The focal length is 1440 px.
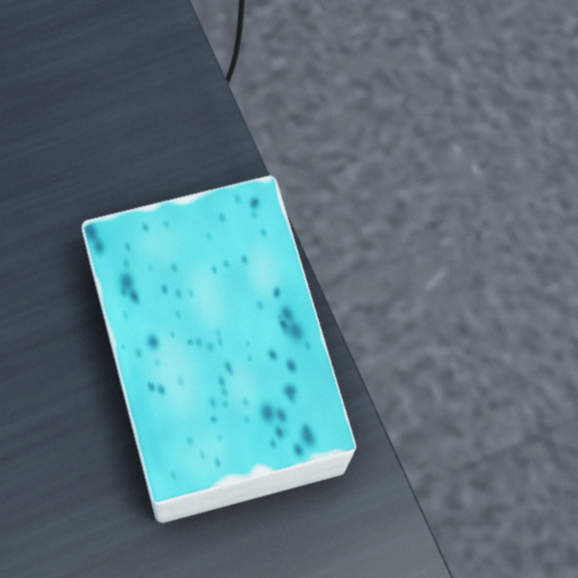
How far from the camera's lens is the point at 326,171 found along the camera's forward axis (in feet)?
2.872

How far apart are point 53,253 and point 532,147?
558 mm

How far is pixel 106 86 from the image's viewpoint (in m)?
0.392

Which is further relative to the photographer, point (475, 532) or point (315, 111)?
point (315, 111)

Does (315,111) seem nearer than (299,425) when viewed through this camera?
No

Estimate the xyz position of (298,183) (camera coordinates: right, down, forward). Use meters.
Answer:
(0.006, -0.064, 0.872)

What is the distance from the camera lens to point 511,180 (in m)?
0.880

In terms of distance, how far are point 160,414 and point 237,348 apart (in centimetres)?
2.4

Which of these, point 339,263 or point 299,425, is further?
point 339,263

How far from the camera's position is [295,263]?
347 mm

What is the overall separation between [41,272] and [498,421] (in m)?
0.501

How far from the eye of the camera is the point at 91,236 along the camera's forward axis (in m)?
0.347

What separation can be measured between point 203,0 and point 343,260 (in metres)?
0.191

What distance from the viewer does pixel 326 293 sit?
0.852m

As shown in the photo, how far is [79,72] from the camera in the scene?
1.290 feet

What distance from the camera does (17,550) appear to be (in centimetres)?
35.3

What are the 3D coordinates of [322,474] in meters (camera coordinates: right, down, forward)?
(0.008, 0.045, 0.352)
